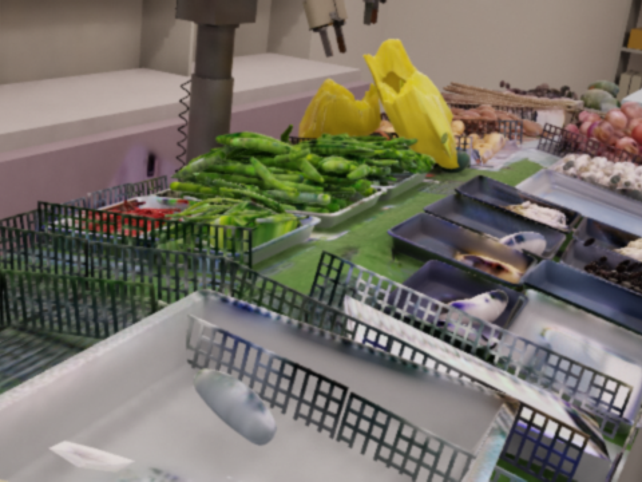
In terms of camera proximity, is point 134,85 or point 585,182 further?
point 134,85

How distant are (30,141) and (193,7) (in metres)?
0.82

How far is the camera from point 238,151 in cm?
261.0

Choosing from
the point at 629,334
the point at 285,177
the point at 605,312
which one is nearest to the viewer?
the point at 629,334

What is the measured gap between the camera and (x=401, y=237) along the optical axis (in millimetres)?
2174

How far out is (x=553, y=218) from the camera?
2.58 metres

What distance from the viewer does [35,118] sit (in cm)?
354.1

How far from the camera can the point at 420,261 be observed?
2194 millimetres

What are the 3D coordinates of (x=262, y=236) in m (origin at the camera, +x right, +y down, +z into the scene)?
(-0.135, -0.011, 2.106)

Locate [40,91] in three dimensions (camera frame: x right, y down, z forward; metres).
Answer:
(-1.258, -0.670, 4.047)

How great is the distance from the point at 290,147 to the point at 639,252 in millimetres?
987

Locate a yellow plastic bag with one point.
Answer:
[428,118]

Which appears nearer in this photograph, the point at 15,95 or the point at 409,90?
the point at 409,90

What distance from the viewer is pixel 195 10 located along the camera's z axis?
3131 mm

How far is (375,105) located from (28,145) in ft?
4.32

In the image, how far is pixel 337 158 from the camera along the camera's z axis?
2.53m

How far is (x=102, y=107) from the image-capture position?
12.693 ft

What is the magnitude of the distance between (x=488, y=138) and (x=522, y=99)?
80.6cm
